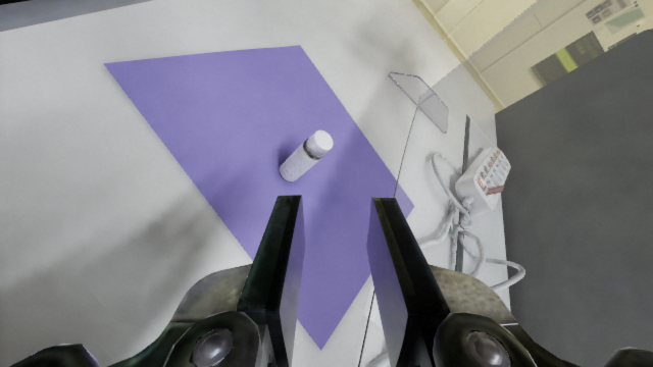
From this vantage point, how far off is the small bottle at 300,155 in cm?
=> 22.9 cm
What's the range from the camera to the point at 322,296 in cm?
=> 24.3 cm
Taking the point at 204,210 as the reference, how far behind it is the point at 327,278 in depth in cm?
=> 4.0 cm
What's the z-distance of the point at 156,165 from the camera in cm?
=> 20.5 cm
